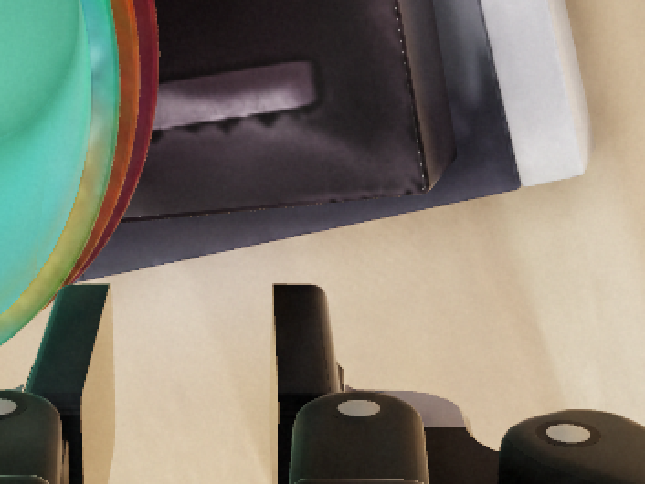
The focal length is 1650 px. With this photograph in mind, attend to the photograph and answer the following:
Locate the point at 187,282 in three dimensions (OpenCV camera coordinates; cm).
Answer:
(-3.2, 1.0, 39.4)

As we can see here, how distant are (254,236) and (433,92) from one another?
0.058 meters

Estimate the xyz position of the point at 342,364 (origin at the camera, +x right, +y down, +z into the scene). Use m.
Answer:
(0.005, 0.029, 0.389)

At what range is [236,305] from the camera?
392 millimetres

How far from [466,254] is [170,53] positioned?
88 mm

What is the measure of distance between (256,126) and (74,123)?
0.050m

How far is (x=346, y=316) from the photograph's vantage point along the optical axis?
0.385m

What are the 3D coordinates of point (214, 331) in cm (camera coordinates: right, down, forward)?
(-2.6, 2.1, 39.6)

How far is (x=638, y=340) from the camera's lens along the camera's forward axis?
36.7 cm

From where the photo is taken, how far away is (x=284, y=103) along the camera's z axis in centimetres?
32.1

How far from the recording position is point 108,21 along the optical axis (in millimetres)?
248

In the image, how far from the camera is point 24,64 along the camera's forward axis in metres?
0.316

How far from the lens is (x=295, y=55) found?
0.317m

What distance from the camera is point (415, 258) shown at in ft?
1.232

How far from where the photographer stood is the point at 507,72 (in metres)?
0.337
